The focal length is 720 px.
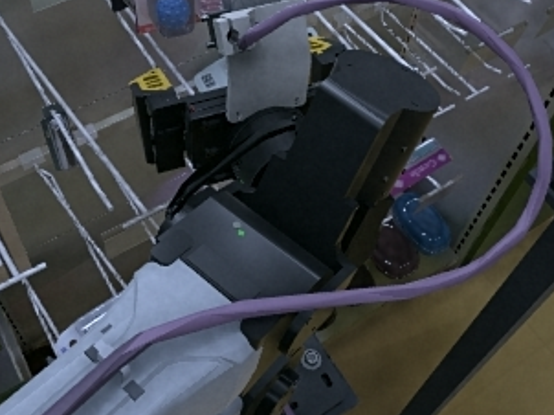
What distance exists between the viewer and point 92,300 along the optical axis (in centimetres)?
150.4

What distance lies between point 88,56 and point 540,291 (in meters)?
0.628

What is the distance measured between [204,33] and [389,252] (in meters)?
0.780

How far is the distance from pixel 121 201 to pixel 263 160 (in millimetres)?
878

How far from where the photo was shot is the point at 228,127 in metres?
0.458

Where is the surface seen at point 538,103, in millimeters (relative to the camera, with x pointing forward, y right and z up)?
(352, 125, 51)

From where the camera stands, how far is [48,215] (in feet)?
3.828

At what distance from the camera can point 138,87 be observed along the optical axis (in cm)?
47.6

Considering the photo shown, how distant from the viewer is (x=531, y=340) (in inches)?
68.21

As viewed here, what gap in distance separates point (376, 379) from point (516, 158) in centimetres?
59.3

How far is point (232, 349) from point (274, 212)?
0.096 meters

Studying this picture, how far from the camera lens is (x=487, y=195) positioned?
4.906 ft

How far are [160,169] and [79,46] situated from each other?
18.94 inches

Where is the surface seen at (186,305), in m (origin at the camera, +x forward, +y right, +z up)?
(0.310, -0.039, -0.041)

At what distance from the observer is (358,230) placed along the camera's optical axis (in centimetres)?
38.5

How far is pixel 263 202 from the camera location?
0.381 meters

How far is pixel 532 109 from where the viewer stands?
354 millimetres

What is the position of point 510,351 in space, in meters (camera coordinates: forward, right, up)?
(1.716, 0.522, -0.316)
